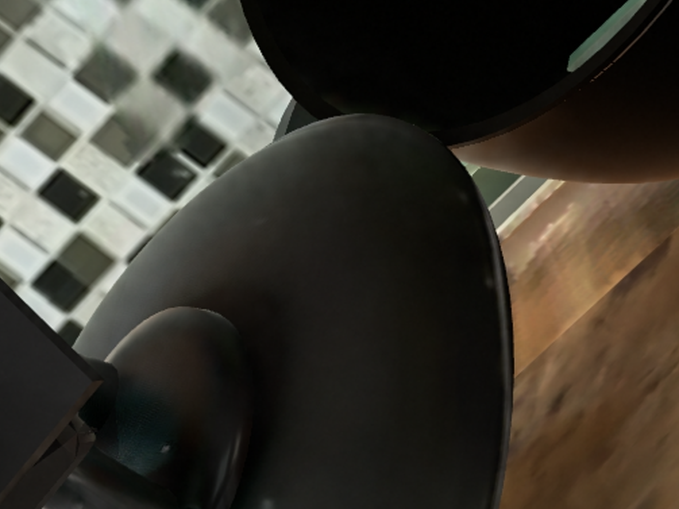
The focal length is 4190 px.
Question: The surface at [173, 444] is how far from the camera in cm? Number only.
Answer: 91.1

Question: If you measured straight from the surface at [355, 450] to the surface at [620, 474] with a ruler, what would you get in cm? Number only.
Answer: 11.3

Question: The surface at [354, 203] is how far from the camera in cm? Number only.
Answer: 92.6

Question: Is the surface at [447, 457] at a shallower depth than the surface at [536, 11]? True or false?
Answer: true

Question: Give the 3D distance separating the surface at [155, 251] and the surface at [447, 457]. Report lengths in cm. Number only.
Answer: 13.2

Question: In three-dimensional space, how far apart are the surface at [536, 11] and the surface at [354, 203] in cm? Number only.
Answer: 15.1

